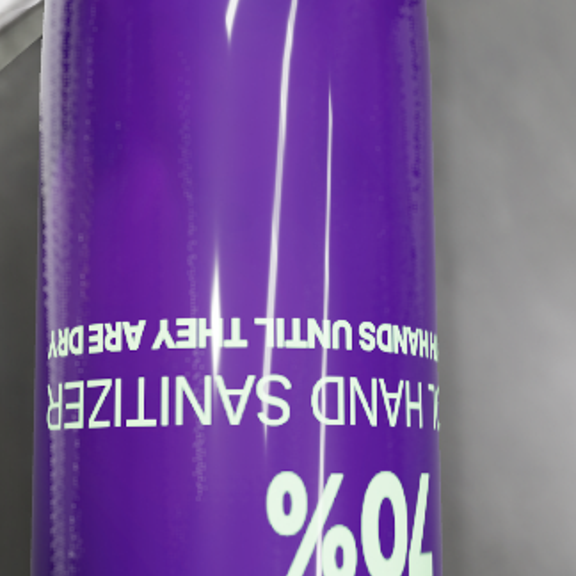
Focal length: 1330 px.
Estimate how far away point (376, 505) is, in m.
0.138
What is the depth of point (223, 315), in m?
0.136
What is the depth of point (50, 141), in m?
0.151
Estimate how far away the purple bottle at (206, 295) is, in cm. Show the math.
Physical size ≈ 4.5 cm
Endpoints: (35, 295), (435, 295)
Apparent size = 435 - 35 = 400 px
Distance = focal length * physical size / apparent size = 1330 * 4.5 / 400 = 15.0 cm
